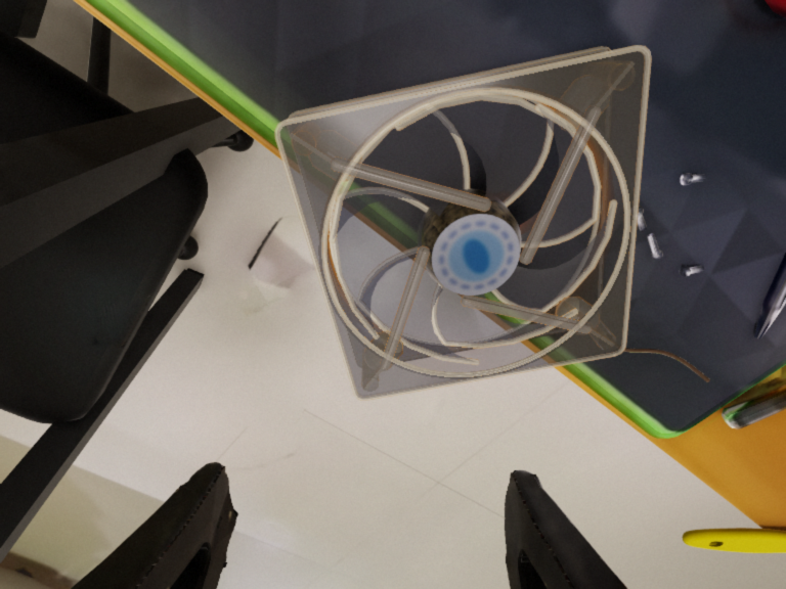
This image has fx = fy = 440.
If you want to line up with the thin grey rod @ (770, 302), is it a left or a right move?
I'd say right.

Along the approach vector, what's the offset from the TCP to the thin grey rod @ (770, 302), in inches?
4.6 in along the approach axis.

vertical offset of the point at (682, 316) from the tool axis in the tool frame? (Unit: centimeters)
You'd move 3.3 cm down.

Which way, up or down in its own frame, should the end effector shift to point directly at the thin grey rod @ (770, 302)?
Move the gripper down.

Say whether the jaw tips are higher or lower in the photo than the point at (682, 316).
The jaw tips are lower in the photo.

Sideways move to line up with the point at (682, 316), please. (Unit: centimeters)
Best guess: 14.7 cm to the right.

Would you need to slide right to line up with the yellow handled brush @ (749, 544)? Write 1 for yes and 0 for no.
1

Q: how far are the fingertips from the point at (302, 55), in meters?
Close to 0.141 m.

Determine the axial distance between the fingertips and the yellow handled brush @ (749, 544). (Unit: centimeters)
About 11.6 cm.

